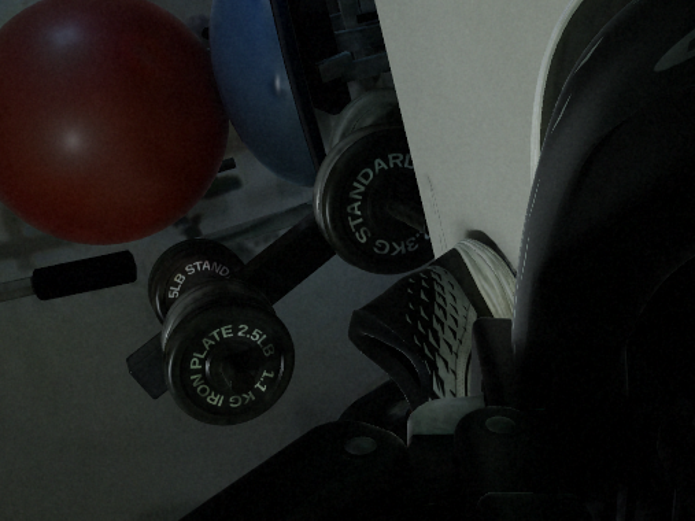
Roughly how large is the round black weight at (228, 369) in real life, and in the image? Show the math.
Physical size: about 15.2 cm
Endpoints: (228, 278), (228, 426)
Size in the image = 426 - 278 = 148 px
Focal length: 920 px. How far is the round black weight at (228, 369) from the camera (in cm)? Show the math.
Distance = focal length * physical size / size in the image = 920 * 15.2 / 148 = 94.5 cm
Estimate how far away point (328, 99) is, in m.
2.02
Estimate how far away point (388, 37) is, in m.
0.68
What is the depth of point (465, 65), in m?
0.57
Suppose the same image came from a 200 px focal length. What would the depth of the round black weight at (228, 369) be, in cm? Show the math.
Distance = focal length * physical size / size in the image = 200 * 15.2 / 148 = 20.5 cm
